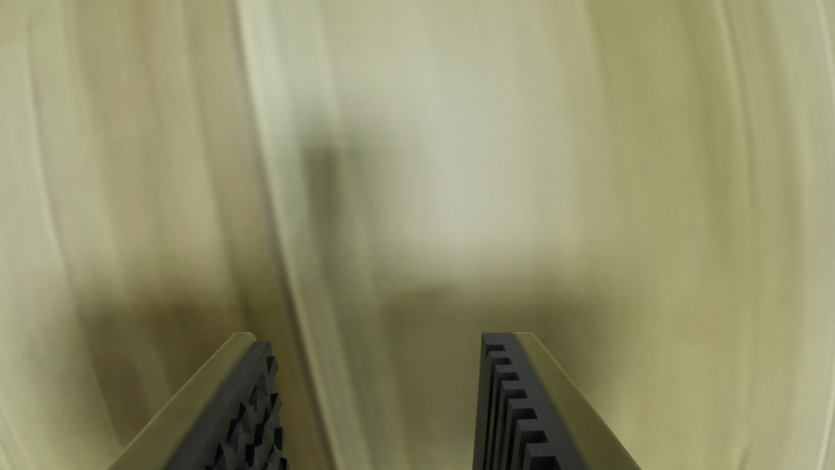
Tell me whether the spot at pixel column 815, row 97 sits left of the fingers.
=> no
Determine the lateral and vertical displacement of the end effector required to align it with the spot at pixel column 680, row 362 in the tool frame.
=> right: 8.3 centimeters / down: 2.1 centimeters
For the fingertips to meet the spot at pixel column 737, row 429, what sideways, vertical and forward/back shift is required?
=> right: 11.3 centimeters / down: 4.6 centimeters / forward: 5.9 centimeters
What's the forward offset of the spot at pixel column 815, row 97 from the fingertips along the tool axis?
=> 6.8 centimeters
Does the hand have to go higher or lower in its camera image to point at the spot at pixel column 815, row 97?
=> up
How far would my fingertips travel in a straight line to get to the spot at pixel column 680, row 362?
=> 10.4 centimeters
